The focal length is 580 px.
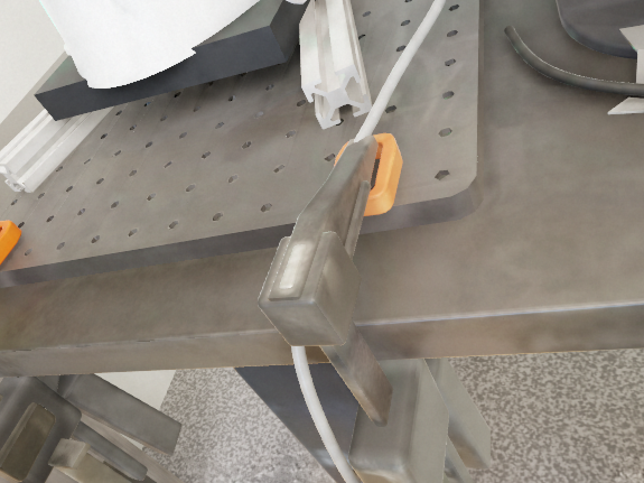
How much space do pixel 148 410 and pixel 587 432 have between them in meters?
0.732

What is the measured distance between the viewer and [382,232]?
0.230 meters

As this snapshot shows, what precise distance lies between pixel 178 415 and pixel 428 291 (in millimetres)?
1110

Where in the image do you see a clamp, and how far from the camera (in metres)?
(15, 433), 0.311 metres

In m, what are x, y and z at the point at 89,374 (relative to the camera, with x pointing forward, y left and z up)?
(0.363, 0.149, -0.085)

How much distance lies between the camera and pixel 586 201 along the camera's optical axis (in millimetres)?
202

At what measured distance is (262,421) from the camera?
3.658 ft

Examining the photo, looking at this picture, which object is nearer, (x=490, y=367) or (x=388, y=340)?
(x=388, y=340)

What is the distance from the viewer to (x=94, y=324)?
0.265 meters

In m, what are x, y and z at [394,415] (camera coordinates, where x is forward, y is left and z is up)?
(0.220, -0.027, -0.065)

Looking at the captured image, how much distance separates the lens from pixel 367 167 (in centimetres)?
21.7

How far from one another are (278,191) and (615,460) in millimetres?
815

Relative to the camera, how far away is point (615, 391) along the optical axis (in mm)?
921

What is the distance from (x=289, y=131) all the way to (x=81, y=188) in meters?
0.139

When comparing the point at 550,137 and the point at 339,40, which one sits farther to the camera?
the point at 339,40

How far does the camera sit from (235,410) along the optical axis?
3.792 ft

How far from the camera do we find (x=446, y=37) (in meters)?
0.285

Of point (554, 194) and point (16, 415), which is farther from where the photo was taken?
point (16, 415)
